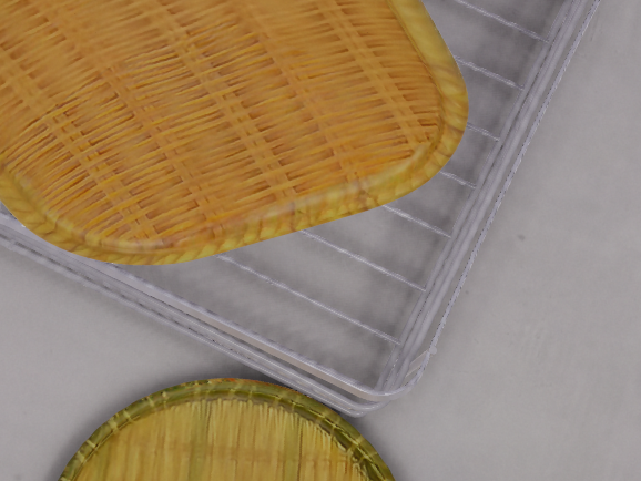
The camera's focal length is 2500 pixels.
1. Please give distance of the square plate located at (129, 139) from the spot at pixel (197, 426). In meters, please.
The straight-line distance between the square plate located at (129, 139) and the spot at pixel (197, 426) is 0.22 metres.
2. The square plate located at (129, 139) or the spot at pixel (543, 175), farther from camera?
Between the square plate located at (129, 139) and the spot at pixel (543, 175), the one lying at greater depth is the spot at pixel (543, 175).
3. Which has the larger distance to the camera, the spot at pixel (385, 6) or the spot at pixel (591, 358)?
Comparing the spot at pixel (385, 6) with the spot at pixel (591, 358), the object at greater depth is the spot at pixel (591, 358).
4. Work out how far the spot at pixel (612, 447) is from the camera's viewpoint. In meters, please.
The distance from the camera to the spot at pixel (612, 447) is 1.24 metres.
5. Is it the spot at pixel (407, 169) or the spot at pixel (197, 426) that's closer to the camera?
For the spot at pixel (407, 169) versus the spot at pixel (197, 426), closer to the camera is the spot at pixel (407, 169).
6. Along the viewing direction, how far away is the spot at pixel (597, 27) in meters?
Relative to the camera, the spot at pixel (597, 27) sits at a depth of 1.32 metres.
